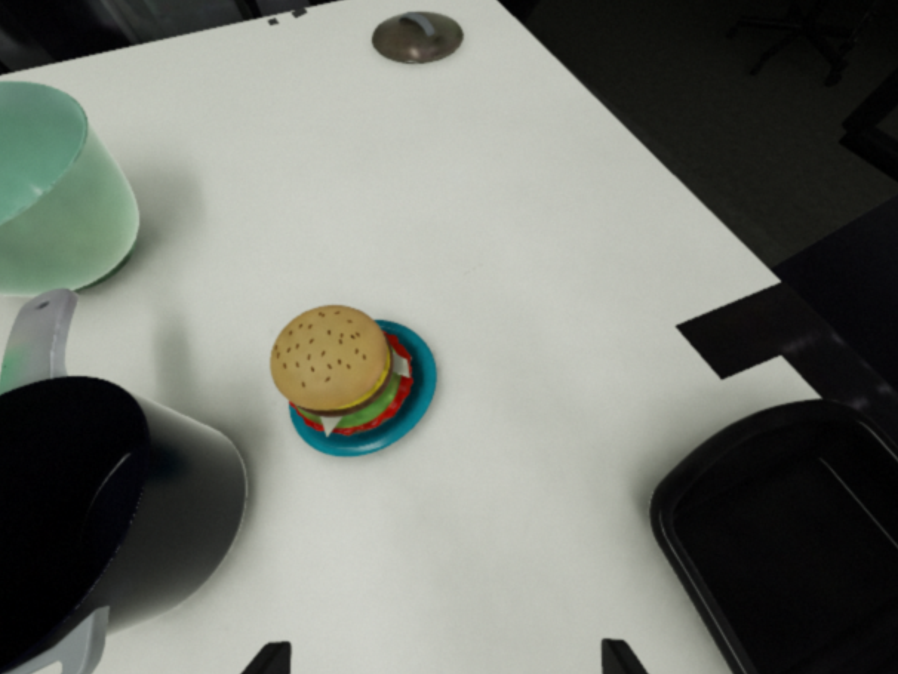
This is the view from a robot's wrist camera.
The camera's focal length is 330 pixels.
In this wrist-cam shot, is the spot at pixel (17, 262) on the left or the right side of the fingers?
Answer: left
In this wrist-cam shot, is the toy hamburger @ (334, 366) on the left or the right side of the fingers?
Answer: left
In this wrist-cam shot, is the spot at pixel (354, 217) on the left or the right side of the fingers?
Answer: left
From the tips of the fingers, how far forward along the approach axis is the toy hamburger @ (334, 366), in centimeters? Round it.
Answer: 6
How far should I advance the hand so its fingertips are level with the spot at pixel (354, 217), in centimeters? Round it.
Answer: 17
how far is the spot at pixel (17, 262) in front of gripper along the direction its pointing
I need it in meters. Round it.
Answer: 0.09
